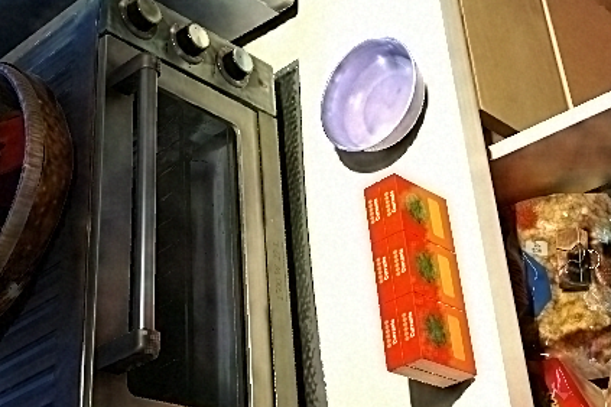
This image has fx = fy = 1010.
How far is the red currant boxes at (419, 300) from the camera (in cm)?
81.6
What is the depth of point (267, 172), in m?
0.997
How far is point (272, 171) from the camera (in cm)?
100.4
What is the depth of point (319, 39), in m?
1.096
